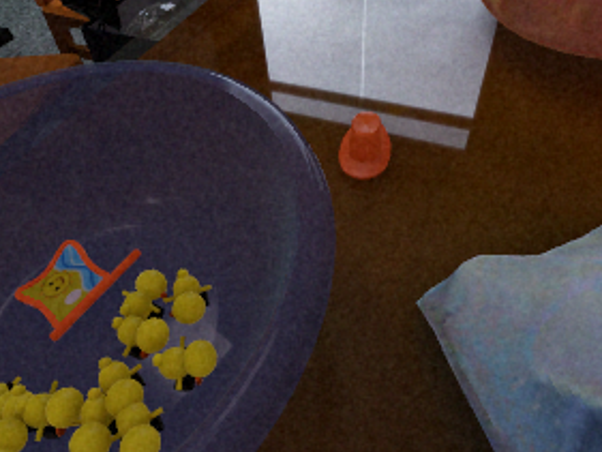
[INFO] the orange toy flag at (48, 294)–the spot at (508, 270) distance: 22.1 centimeters.
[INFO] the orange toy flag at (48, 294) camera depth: 22.8 centimeters.
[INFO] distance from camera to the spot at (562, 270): 17.5 centimeters.
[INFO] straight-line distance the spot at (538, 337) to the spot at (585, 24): 22.0 centimeters.
